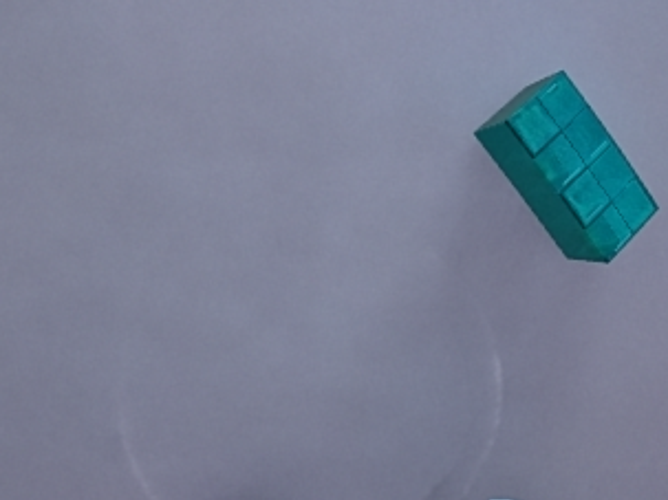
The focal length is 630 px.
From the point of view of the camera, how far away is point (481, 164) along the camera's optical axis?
14.9 cm

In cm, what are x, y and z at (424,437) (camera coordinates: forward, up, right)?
(15.1, -4.7, 2.2)

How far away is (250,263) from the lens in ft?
0.468

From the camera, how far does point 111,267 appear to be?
0.453 feet

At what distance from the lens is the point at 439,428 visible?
151 mm

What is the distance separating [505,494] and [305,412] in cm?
5.9

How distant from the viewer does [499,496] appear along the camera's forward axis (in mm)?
155

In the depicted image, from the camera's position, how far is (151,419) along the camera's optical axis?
0.141 metres

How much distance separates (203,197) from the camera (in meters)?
0.140

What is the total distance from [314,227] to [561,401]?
0.261 ft

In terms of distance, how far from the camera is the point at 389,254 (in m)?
0.147

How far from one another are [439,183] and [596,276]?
0.163ft

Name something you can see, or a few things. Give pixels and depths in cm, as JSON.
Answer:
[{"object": "teal brick", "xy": [558, 172], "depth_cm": 13.0}]

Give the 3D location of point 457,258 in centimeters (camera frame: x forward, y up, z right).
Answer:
(15.0, -0.2, 3.0)

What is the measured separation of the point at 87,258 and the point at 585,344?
12.6 centimetres
